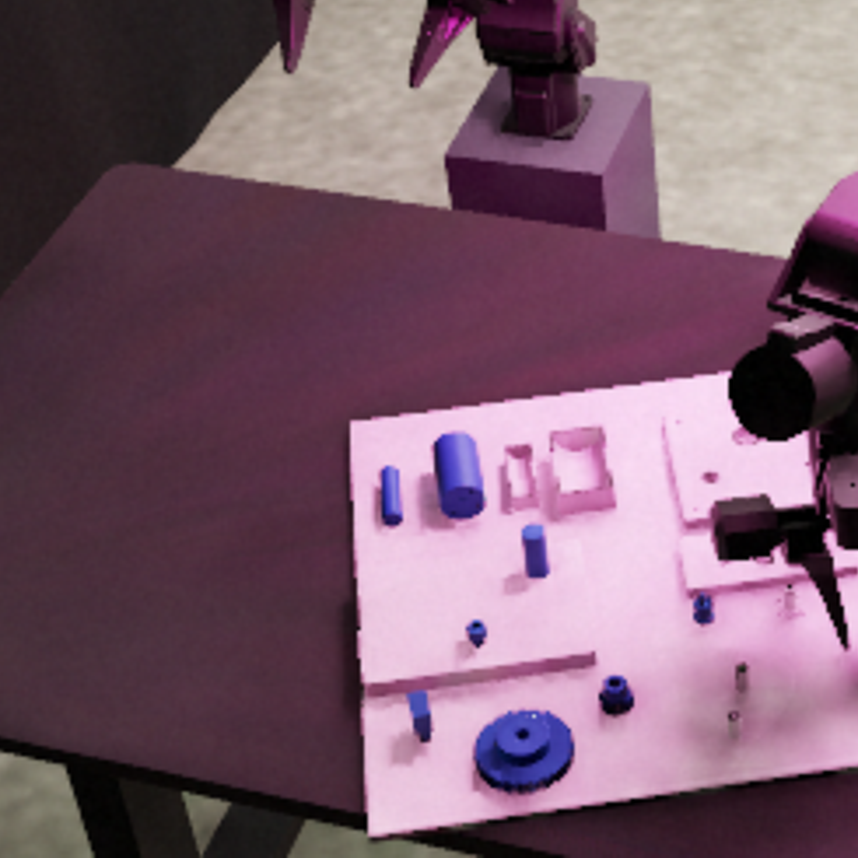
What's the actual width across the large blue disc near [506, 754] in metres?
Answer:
0.06 m
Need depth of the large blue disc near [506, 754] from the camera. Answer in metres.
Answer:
1.48 m
